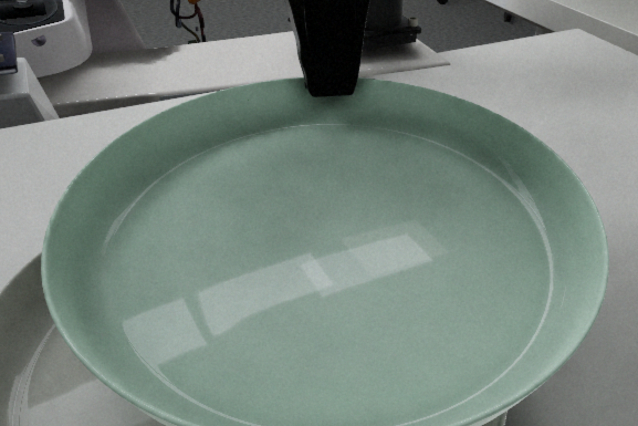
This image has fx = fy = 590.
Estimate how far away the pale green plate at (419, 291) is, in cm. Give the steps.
True size: about 17.8 cm
Opposite edges: (40, 263), (608, 263)
Size in the image = 608 - 40 = 568 px
Depth = focal length * true size / size in the image = 590 * 17.8 / 568 = 18.5 cm
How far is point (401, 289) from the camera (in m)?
0.20
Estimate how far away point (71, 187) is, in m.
0.20
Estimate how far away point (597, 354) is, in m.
0.25
